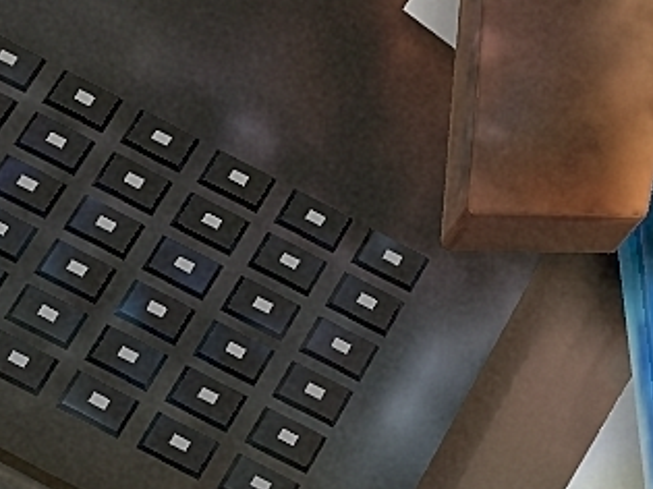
The 3D distance between the spot at pixel 450,110 and the spot at pixel 214,133 comes to 0.066 m.
Measured point to point, the spot at pixel 384,108 and the spot at pixel 173,367 are 0.097 m apart.
The spot at pixel 173,367 appears at a camera distance of 0.734 m.
The spot at pixel 384,108 is at a depth of 0.779 m.
